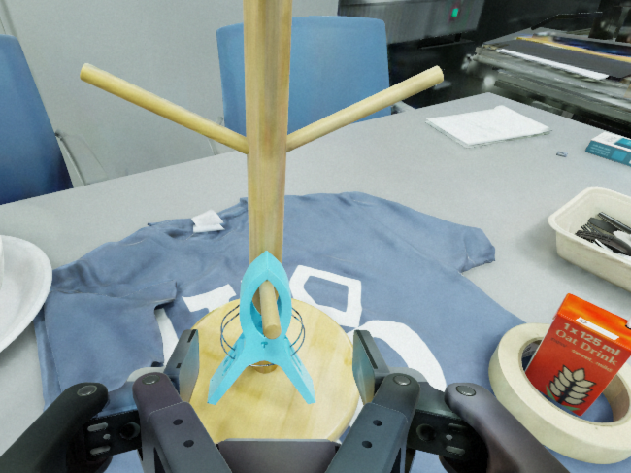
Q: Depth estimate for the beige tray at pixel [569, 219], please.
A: 21.1 in
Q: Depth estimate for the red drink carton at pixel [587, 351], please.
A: 12.8 in
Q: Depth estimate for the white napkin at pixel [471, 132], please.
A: 32.2 in
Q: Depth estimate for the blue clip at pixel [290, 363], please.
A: 10.8 in
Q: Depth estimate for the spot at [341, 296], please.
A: 17.1 in
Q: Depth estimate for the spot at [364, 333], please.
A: 6.8 in
